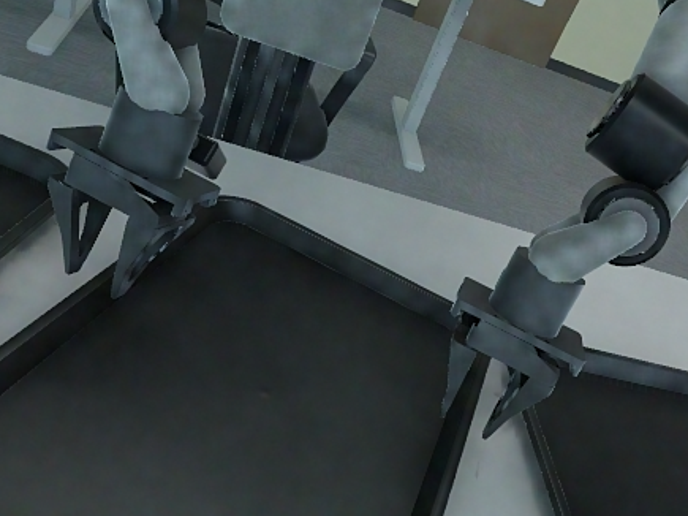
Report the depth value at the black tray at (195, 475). around 482 mm
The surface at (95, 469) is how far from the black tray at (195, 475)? around 59 mm
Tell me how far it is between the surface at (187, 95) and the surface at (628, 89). around 292 mm
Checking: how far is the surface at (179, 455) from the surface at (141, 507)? around 46 mm
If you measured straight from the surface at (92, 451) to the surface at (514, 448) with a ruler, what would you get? around 327 mm
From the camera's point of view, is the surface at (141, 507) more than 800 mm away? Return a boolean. false
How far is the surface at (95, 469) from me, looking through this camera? around 464 mm
